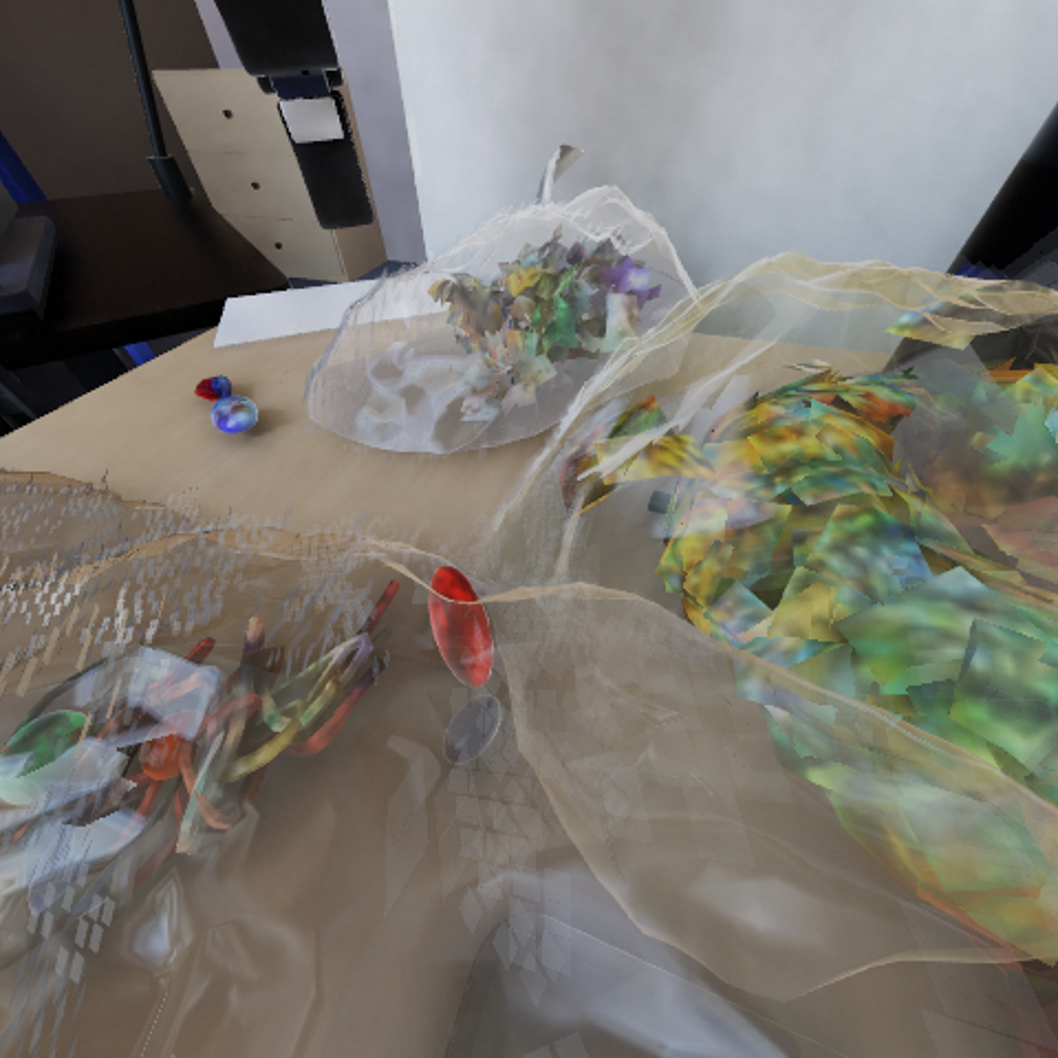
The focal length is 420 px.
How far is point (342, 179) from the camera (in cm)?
16.3
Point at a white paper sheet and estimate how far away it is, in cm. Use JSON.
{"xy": [265, 325], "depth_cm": 29.0}
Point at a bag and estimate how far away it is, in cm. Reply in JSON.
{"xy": [424, 358], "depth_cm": 17.1}
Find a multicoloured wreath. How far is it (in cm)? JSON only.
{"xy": [1037, 635], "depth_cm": 5.1}
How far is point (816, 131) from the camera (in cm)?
26.5
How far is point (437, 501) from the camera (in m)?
0.17
